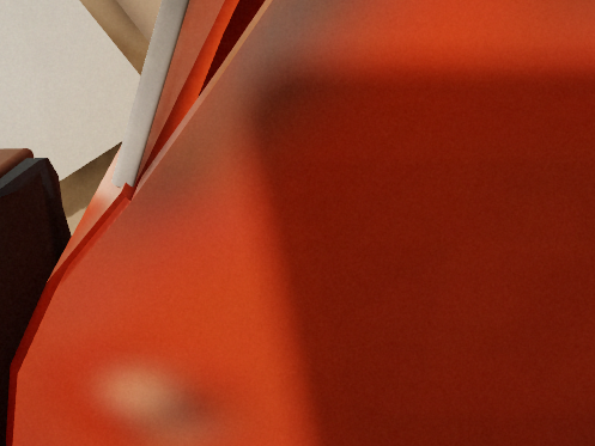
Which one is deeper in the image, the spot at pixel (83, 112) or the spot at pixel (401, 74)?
spot at pixel (83, 112)
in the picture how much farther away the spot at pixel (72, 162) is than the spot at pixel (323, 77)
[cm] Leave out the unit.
15.6
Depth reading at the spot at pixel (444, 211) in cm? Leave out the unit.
3.4
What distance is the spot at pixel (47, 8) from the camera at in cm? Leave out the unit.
16.3
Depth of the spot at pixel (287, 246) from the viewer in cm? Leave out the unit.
3.6
